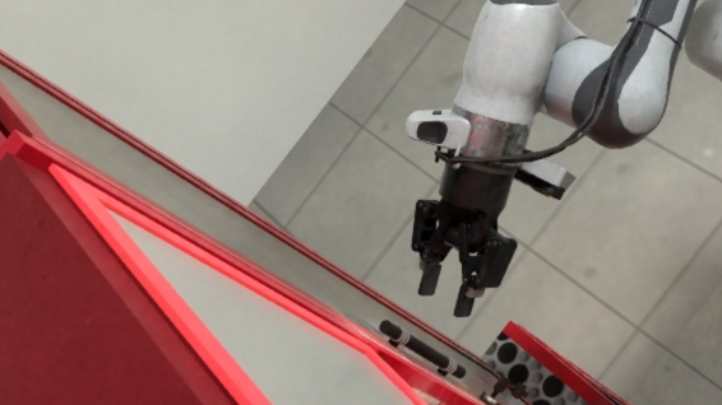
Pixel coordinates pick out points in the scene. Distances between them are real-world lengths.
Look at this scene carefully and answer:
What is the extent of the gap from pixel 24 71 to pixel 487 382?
32.42 inches

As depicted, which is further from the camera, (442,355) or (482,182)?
(442,355)

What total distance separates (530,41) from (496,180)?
0.495 ft

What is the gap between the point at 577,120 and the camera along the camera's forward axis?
3.905 feet

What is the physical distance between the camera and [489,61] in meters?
1.19

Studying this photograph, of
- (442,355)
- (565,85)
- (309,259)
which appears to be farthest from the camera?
(309,259)

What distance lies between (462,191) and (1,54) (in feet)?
1.65

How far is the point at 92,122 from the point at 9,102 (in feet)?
0.92

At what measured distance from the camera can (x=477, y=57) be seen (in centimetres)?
119.6

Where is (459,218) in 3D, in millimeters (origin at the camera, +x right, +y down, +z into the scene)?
(108, 17, 1259)

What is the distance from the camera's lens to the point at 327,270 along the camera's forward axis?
154.2 centimetres

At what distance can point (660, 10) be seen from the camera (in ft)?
3.80

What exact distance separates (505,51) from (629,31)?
12.5cm

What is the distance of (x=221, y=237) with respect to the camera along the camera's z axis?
1.14m

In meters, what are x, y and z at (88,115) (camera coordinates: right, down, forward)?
(-0.295, -0.095, 1.248)

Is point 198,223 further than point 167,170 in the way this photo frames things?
No

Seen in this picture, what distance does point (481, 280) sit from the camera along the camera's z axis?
4.030 feet

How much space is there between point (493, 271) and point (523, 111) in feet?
0.57

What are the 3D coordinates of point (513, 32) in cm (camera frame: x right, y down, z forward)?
(15.6, -17.4, 117.5)

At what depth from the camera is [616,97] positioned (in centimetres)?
114.9

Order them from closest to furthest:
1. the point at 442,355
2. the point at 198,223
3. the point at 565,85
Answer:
the point at 198,223
the point at 565,85
the point at 442,355

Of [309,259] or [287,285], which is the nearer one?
[287,285]

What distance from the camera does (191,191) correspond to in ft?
4.29
